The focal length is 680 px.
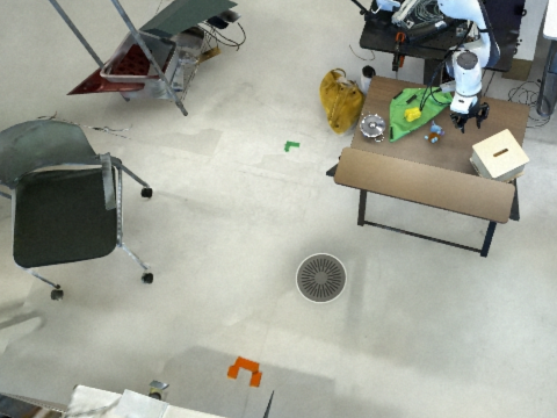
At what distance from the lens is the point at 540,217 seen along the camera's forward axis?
3.15 m

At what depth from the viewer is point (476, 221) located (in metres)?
3.20

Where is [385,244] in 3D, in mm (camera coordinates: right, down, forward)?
(510, 168, 3235)

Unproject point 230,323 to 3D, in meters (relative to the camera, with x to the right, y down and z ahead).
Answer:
(-0.227, 0.538, 3.231)

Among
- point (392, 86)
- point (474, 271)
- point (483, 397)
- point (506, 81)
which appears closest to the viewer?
point (392, 86)

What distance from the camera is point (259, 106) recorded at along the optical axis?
3619 millimetres

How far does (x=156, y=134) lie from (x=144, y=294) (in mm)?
877

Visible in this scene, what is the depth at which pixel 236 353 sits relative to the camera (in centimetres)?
317.6

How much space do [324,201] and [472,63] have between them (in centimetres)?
129.0

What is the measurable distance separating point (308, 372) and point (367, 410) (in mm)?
308

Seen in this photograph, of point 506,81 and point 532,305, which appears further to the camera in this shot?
point 506,81

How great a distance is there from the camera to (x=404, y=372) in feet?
9.90

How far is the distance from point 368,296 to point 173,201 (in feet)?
3.64

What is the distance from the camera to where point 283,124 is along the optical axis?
3.56 meters

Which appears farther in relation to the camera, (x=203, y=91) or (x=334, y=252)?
(x=203, y=91)

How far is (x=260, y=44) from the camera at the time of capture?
3.76 metres

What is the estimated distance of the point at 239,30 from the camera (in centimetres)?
381.4
